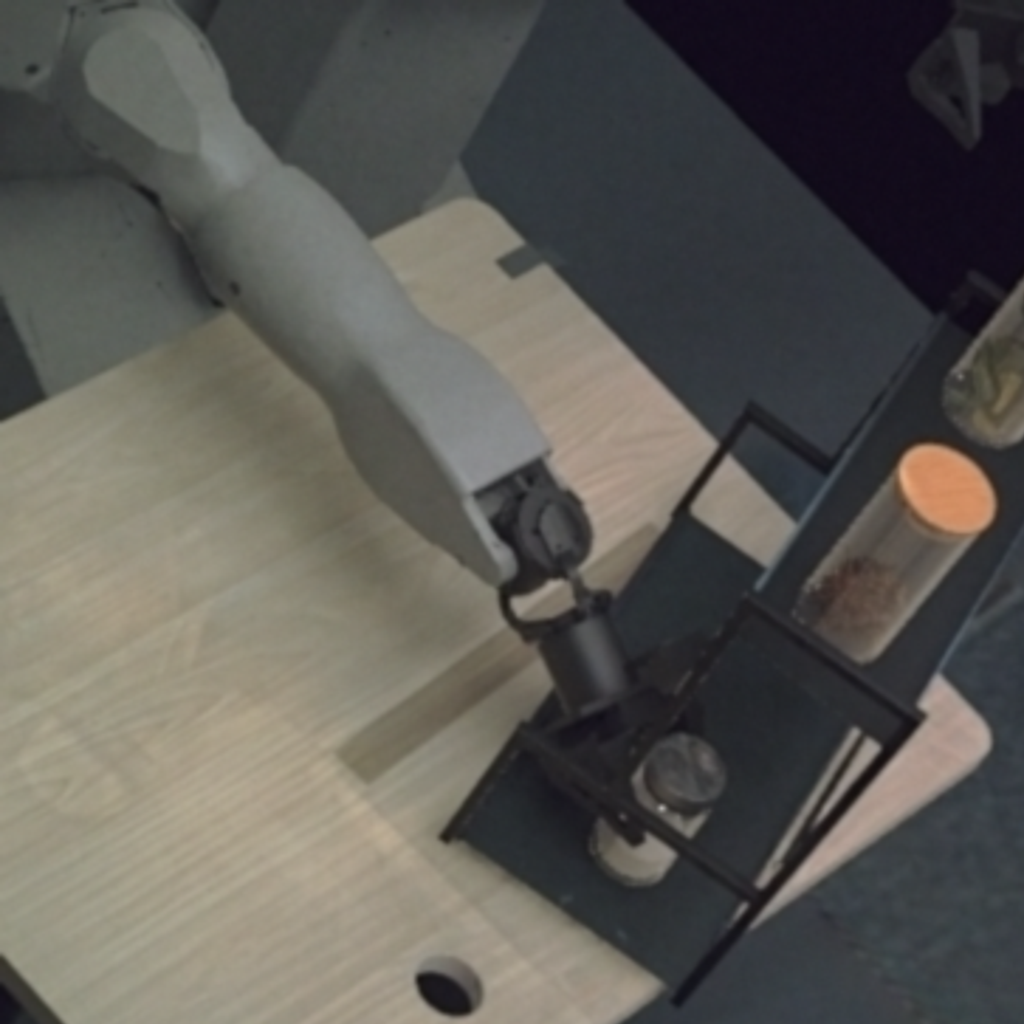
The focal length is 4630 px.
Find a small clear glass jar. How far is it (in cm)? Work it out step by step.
Position in the image: (655, 856)
Edges: (589, 842), (668, 868)
Apparent size = √((668 − 589)² + (868 − 842)²) = 83 px
True size ≈ 5.8 cm
Distance from the camera = focal length × true size ÷ apparent size = 4630 × 5.8 ÷ 83 = 323.5 cm
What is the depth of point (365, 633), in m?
3.269
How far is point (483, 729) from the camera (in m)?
3.264
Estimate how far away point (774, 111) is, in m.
4.751
